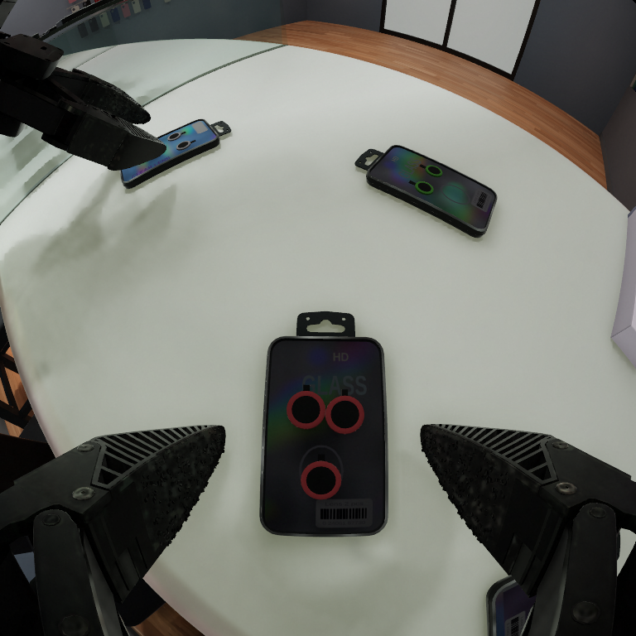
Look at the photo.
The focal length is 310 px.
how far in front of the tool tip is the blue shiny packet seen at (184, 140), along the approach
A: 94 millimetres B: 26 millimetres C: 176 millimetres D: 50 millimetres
A
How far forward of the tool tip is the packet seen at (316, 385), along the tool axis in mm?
7 millimetres
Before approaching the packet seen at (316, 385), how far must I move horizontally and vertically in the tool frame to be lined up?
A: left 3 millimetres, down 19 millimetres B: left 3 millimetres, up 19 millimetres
B
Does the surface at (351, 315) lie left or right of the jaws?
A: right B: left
A
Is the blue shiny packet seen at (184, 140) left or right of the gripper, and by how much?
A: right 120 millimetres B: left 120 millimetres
B
